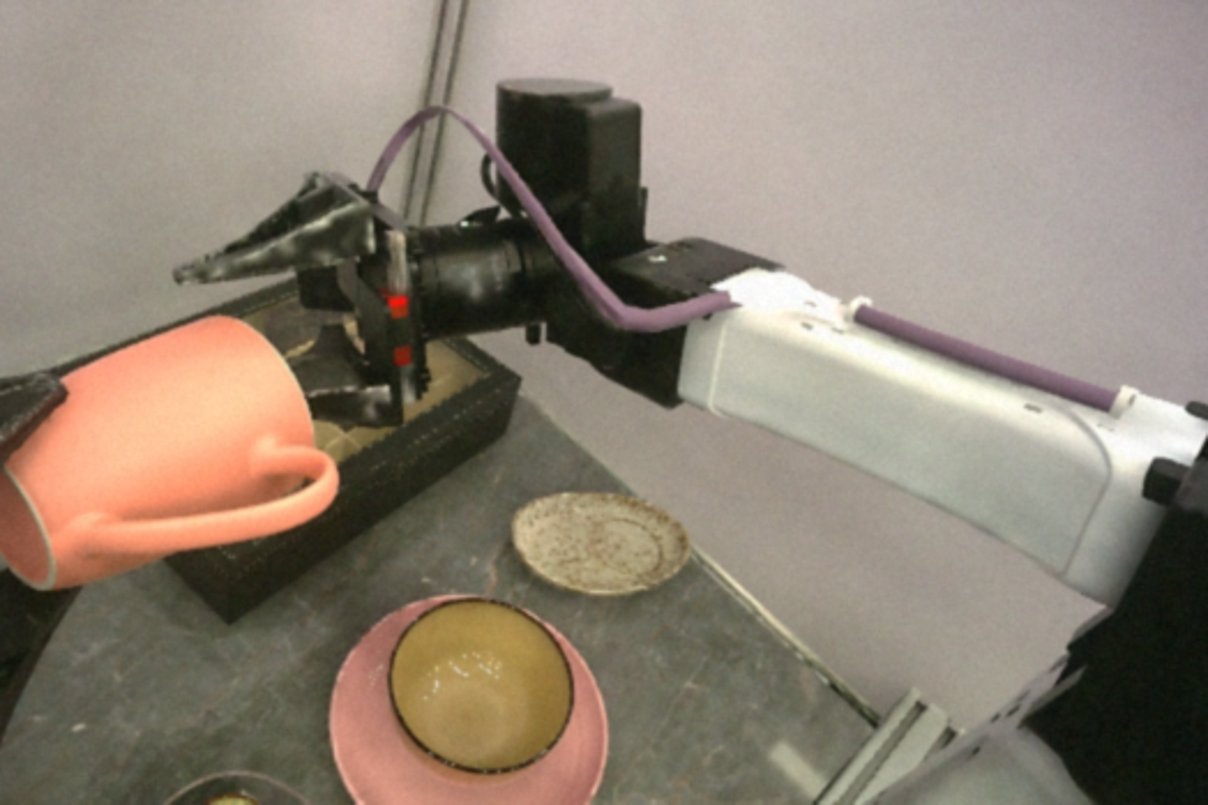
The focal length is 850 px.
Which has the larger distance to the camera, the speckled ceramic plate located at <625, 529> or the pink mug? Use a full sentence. Checking the speckled ceramic plate located at <625, 529> against the pink mug, the farther from the camera turns out to be the speckled ceramic plate.
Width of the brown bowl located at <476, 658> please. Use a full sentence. The true width of the brown bowl located at <476, 658> is 13.0 centimetres.
